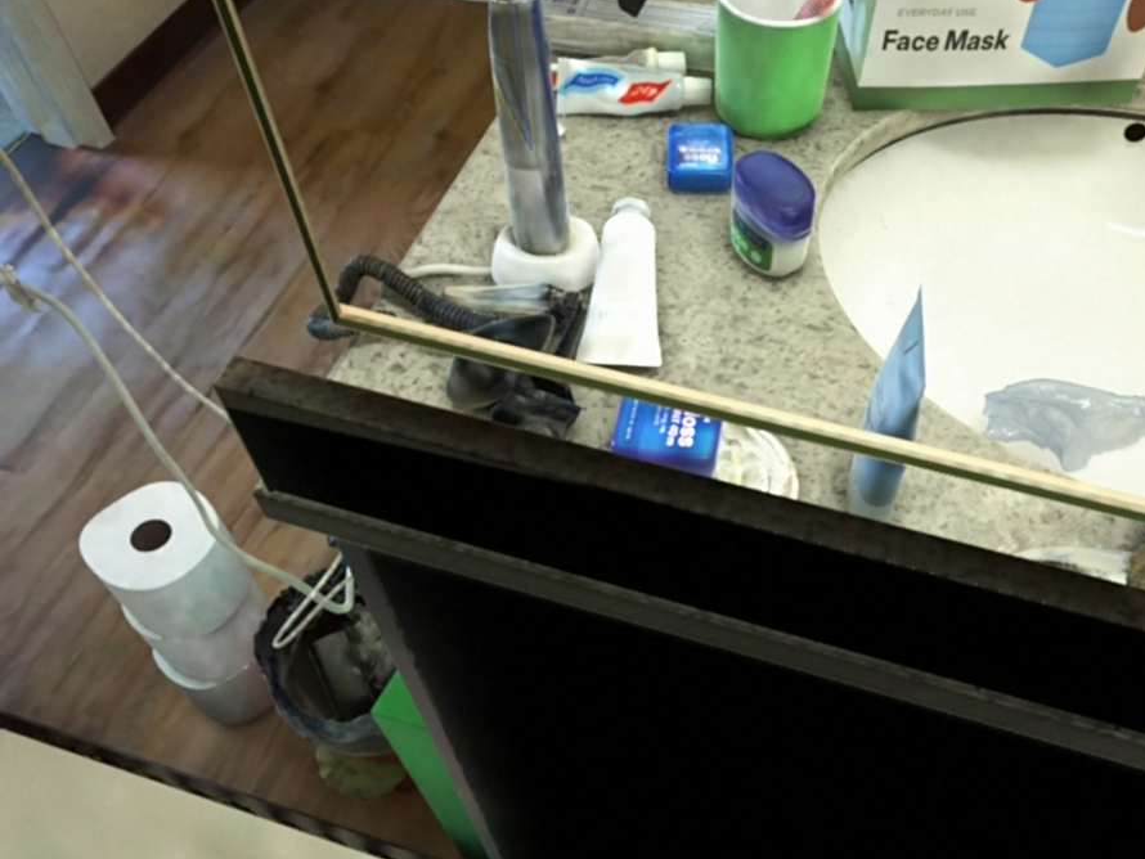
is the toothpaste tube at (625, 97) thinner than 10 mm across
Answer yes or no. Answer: No.
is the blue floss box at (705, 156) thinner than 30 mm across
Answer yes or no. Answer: No.
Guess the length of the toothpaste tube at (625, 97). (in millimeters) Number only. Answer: 83
